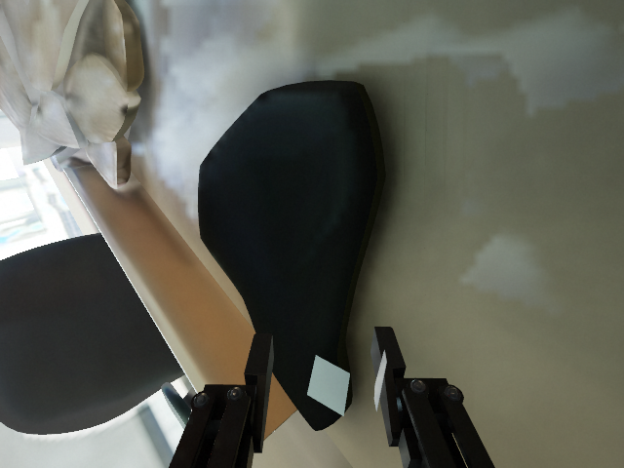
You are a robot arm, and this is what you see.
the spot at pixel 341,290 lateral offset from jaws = 1 centimeter right
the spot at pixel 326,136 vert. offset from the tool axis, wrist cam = 7 centimeters up
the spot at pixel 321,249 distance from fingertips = 5 centimeters
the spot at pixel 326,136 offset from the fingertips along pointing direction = 5 centimeters
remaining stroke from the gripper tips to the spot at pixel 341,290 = 4 centimeters
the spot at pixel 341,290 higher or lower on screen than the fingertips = higher
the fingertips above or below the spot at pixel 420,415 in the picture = above
